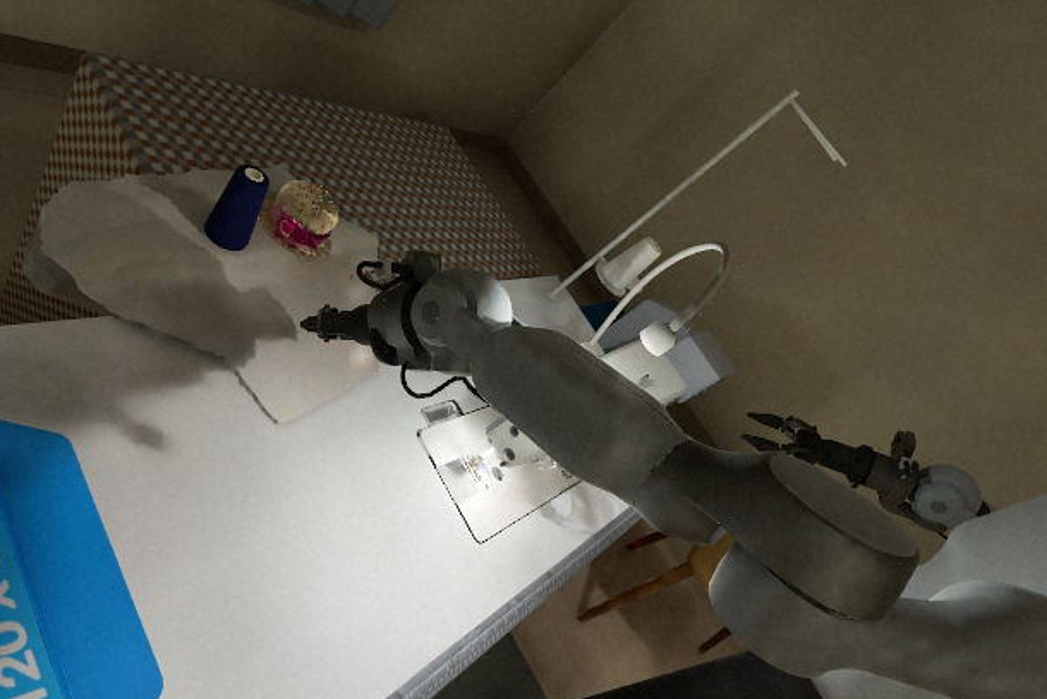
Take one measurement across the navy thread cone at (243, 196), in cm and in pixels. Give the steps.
True size ≈ 11.4 cm
Opposite edges: (219, 247), (258, 168)
Size in the image = sqrt((258 - 219)^2 + (247 - 168)^2) = 88 px
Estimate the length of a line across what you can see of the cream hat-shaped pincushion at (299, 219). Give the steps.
True size ≈ 10.7 cm
Opposite edges: (288, 250), (313, 184)
Size in the image = sqrt((313 - 288)^2 + (250 - 184)^2) = 71 px
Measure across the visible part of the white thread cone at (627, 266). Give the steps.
True size ≈ 11.2 cm
Opposite edges: (607, 281), (657, 244)
Size in the image = sqrt((657 - 607)^2 + (281 - 244)^2) = 62 px
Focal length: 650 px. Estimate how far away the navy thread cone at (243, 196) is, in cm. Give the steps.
Distance = focal length * true size / size in the image = 650 * 11.4 / 88 = 84.2 cm
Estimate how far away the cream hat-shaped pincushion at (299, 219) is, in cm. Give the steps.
Distance = focal length * true size / size in the image = 650 * 10.7 / 71 = 98.0 cm
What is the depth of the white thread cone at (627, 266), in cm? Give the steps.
Distance = focal length * true size / size in the image = 650 * 11.2 / 62 = 117.4 cm
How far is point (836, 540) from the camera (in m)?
0.38
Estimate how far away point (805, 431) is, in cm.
115.7
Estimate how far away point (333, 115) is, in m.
1.30
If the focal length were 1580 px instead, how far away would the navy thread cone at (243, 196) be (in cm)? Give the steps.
Distance = focal length * true size / size in the image = 1580 * 11.4 / 88 = 204.7 cm
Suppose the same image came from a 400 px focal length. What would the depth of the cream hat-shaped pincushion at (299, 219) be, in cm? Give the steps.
Distance = focal length * true size / size in the image = 400 * 10.7 / 71 = 60.3 cm
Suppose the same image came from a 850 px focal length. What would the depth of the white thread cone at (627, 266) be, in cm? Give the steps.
Distance = focal length * true size / size in the image = 850 * 11.2 / 62 = 153.5 cm
